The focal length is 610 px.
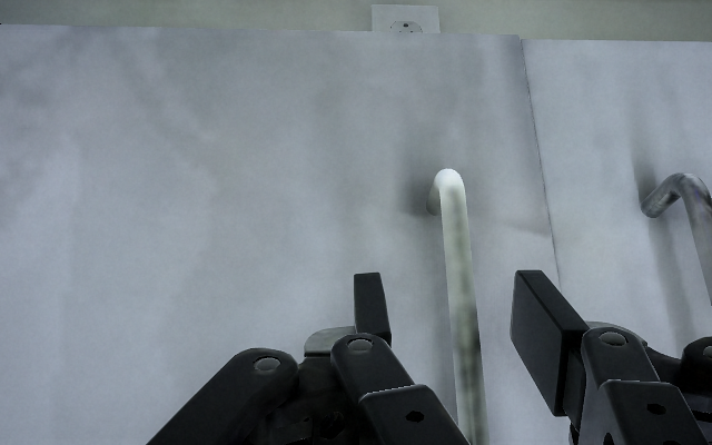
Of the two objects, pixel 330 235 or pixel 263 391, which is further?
pixel 330 235

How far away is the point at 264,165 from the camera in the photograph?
21.6cm

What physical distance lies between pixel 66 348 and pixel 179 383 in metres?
0.04

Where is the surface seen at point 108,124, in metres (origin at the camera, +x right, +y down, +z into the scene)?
(-0.089, -0.035, 0.220)

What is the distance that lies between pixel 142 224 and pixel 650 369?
0.16 m

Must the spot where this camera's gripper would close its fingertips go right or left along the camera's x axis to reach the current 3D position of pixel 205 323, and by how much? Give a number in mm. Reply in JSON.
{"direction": "left", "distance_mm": 72}

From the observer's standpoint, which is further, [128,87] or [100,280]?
[128,87]

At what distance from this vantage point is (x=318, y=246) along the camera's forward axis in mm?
204

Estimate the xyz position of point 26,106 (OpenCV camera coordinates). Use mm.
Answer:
(-119, -42, 222)

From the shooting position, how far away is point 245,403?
0.10m

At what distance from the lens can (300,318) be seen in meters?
0.19

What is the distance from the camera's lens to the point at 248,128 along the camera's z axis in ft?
0.73

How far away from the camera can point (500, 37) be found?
0.24 m

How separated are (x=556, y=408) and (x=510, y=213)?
3.42 inches

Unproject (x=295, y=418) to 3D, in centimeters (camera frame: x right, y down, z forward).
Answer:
(-1.1, 3.7, 11.5)

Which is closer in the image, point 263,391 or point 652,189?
point 263,391

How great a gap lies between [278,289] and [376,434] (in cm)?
10.7

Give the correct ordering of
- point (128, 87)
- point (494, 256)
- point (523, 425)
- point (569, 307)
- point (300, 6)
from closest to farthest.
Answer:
point (569, 307) → point (523, 425) → point (494, 256) → point (128, 87) → point (300, 6)

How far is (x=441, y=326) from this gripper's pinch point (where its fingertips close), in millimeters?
26

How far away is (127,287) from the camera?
0.20m

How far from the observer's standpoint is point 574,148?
0.742 feet

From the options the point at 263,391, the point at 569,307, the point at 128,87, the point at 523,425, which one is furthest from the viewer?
the point at 128,87

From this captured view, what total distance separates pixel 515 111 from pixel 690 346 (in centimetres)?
12.6

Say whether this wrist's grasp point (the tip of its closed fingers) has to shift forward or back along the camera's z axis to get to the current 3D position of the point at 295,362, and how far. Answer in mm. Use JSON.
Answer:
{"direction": "back", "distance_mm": 53}

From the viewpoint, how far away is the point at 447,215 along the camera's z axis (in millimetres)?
179

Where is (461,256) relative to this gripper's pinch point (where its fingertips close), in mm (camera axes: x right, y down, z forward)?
(5, -12, 1)
